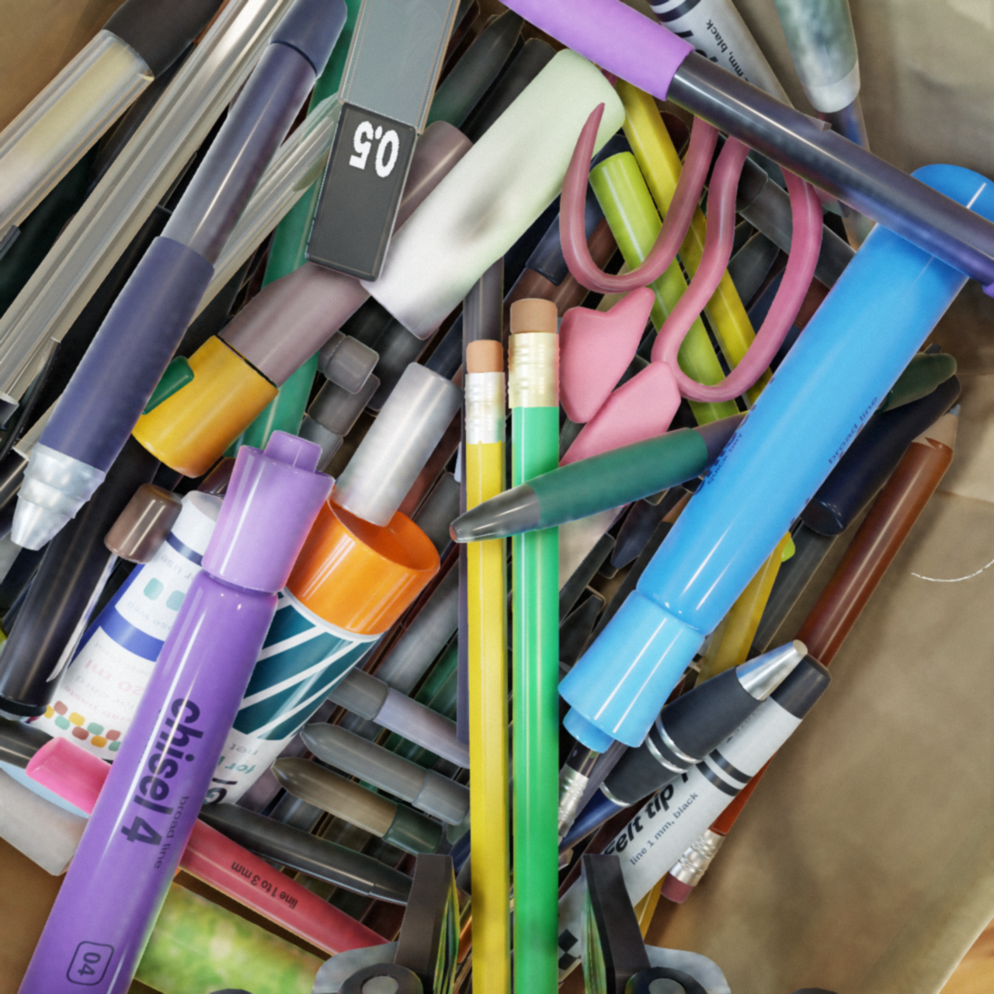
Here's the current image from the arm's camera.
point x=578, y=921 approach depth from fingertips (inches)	0.3
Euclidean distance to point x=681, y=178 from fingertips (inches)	5.7
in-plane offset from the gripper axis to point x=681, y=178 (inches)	right 1.2, up 5.6
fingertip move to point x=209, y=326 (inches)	left 2.4, up 4.5, forward 0.3
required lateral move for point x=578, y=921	right
